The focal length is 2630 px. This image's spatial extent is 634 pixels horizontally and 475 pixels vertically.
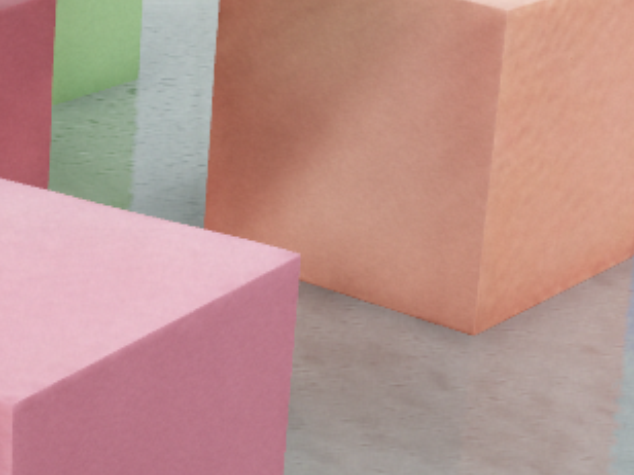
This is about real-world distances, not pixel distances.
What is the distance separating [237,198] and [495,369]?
0.217 feet

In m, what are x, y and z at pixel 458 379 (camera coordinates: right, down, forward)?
(0.024, 0.024, 0.442)

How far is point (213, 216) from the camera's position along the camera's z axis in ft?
1.611

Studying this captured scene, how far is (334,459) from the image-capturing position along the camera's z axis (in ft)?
1.336

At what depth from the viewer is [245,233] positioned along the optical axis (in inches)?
19.18

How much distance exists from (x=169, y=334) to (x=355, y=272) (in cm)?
18.2

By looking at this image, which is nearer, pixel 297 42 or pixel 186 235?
pixel 186 235

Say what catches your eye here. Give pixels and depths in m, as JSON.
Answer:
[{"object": "orange block", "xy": [371, 157], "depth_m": 0.466}]

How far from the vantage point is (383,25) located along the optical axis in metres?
0.458

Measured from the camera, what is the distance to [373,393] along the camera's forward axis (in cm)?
43.4

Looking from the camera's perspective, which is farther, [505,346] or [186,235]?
[505,346]

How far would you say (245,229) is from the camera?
19.17 inches

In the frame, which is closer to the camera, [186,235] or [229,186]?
[186,235]

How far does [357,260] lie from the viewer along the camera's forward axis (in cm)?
47.3

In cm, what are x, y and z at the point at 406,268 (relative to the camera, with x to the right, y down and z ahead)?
(1.6, 0.5, 46.7)

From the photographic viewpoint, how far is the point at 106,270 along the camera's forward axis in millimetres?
308

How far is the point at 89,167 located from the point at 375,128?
0.300 ft
